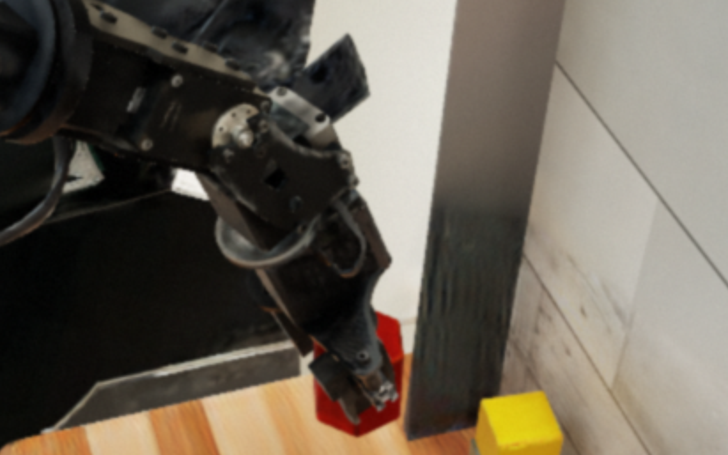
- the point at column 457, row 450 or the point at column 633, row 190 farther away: The point at column 457, row 450
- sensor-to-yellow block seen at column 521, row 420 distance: 58 cm
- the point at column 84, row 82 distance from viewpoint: 38 cm
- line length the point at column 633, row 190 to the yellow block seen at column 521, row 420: 13 cm
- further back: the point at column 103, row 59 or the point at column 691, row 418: The point at column 691, row 418
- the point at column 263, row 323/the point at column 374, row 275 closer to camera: The point at column 374, row 275
